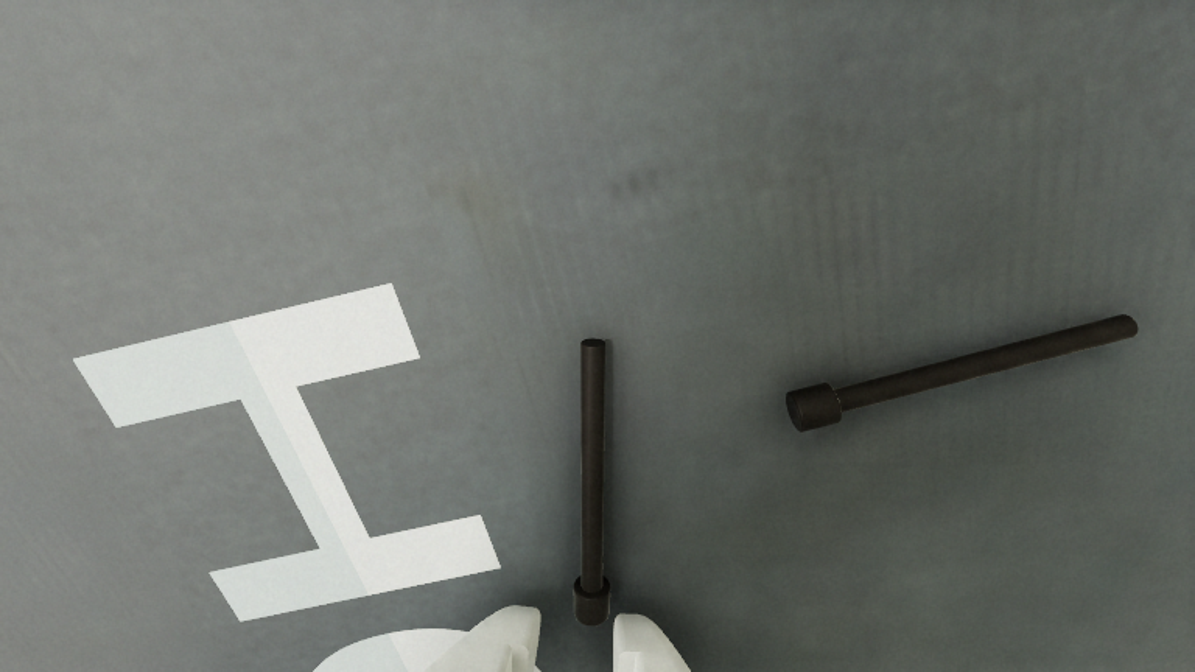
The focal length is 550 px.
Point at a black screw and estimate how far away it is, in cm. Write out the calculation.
Position in the image: (822, 411)
Edge pixels: (789, 414), (1134, 320)
Span in the image = √((1134 - 789)² + (414 - 320)²) = 358 px
Physical span ≈ 4.2 cm
Depth = focal length · physical span / span in the image = 550 · 4.2 / 358 = 6.5 cm
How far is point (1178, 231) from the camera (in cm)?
6.4
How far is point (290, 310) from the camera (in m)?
0.064
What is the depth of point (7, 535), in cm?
7.4
